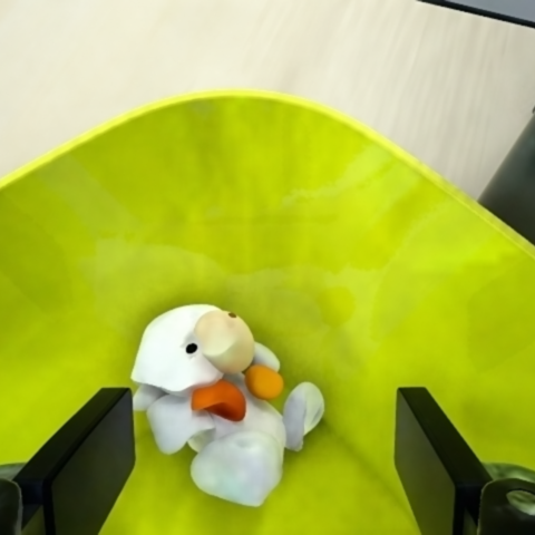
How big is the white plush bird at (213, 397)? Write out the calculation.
Actual span ≈ 4.9 cm
Edge pixels: (143, 334), (282, 459)
Span in pixels = √((282 - 143)² + (459 - 334)²) = 187 px
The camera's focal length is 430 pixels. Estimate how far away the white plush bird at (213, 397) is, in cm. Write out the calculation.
Depth = focal length × actual span / span in pixels = 430 × 4.9 / 187 = 11.3 cm
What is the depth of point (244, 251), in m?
0.13
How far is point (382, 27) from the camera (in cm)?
22.2
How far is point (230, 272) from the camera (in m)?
0.14
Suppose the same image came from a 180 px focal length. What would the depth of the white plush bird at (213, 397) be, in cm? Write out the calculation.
Depth = focal length × actual span / span in pixels = 180 × 4.9 / 187 = 4.7 cm
